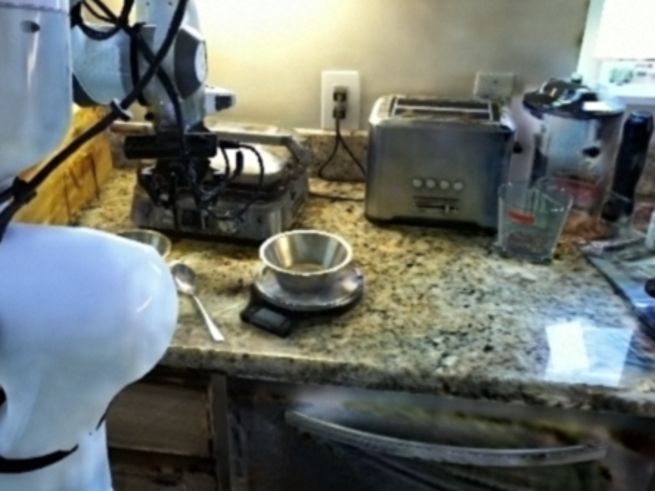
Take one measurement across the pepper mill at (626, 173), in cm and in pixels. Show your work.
Real size ~ 22.1 cm
Edge pixels: (611, 237), (642, 110)
Size in pixels = sqrt((642 - 611)**2 + (237 - 110)**2) = 131 px
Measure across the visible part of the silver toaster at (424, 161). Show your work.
Real size ~ 24.5 cm
Edge pixels: (366, 158), (510, 167)
Size in pixels = sqrt((510 - 366)**2 + (167 - 158)**2) = 144 px
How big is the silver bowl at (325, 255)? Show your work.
Real size ~ 12.6 cm
Edge pixels: (262, 261), (349, 261)
Size in pixels = 349 - 262 = 87 px
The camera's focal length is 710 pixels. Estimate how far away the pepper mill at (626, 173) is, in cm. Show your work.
Depth = focal length * real size / size in pixels = 710 * 22.1 / 131 = 119.8 cm
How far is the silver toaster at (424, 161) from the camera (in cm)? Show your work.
Depth = focal length * real size / size in pixels = 710 * 24.5 / 144 = 120.8 cm
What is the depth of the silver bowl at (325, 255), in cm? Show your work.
Depth = focal length * real size / size in pixels = 710 * 12.6 / 87 = 102.8 cm
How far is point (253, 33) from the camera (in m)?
1.40
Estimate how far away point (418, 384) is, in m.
0.94
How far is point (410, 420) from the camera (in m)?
1.00
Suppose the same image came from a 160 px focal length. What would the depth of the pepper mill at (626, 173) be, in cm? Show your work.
Depth = focal length * real size / size in pixels = 160 * 22.1 / 131 = 27.0 cm
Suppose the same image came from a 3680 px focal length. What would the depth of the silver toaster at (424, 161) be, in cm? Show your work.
Depth = focal length * real size / size in pixels = 3680 * 24.5 / 144 = 626.1 cm
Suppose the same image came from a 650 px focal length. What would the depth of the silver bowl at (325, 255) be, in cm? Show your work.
Depth = focal length * real size / size in pixels = 650 * 12.6 / 87 = 94.1 cm
